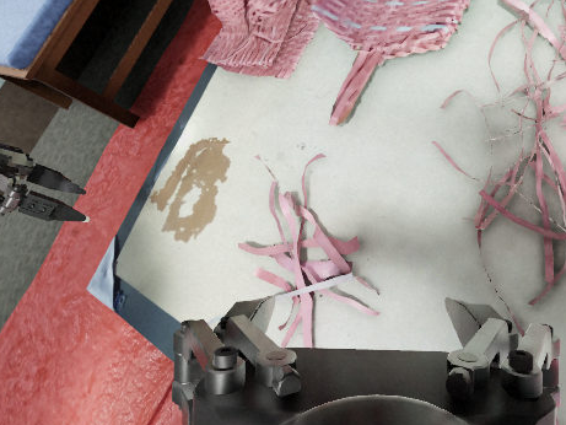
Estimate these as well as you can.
* **depth reading for the pink woven panel at pixel x=383, y=16:** 489 mm
* **viewer distance to the pink strip at pixel x=322, y=242:** 445 mm
* **the pink strip at pixel x=322, y=242 to the pink woven panel at pixel x=383, y=16 straight line:** 294 mm
* **direct distance the point at x=445, y=343–the point at x=263, y=241:** 243 mm
* **the point at x=263, y=241 distance to camera:** 523 mm
* **the point at x=392, y=192 distance from lens:** 432 mm
* **the point at x=139, y=159 z distance from camera:** 1815 mm
* **nearer to lens (the point at x=187, y=60 / the point at x=445, y=343):** the point at x=445, y=343
